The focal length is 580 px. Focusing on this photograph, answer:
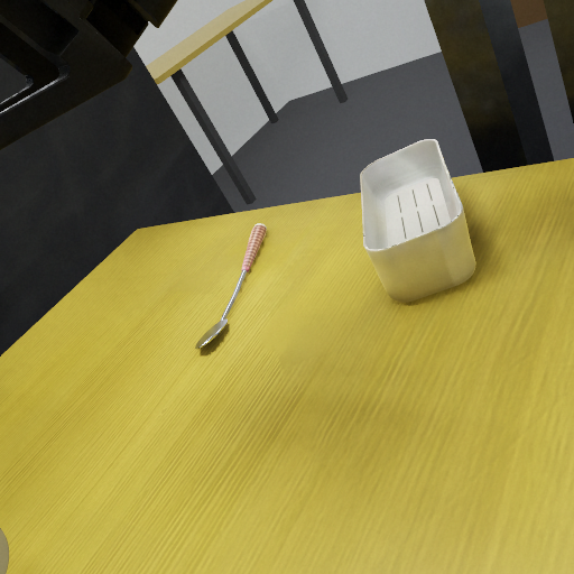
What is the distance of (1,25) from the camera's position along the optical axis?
0.24m

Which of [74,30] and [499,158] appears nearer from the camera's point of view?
[74,30]

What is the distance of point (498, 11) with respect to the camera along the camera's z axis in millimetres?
526

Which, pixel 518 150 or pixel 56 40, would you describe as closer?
pixel 56 40

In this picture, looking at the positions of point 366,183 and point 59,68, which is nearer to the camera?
point 59,68

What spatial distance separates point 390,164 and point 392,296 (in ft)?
0.50

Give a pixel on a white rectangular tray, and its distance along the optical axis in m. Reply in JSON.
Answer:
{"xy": [418, 237], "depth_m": 0.379}

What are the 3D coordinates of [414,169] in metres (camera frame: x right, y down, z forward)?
(0.113, -0.104, 0.513)

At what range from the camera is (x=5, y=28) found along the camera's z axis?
0.24 meters

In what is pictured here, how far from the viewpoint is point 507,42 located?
1.774ft

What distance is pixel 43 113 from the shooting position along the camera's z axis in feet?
0.66

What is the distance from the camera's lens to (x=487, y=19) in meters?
0.51

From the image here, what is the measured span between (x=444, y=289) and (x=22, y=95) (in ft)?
0.94

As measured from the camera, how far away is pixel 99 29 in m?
0.21

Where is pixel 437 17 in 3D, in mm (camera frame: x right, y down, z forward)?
(136, -242, 520)

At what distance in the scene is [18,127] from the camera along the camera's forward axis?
0.20 meters

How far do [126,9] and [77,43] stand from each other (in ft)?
0.11

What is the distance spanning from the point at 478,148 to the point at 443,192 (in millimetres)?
141
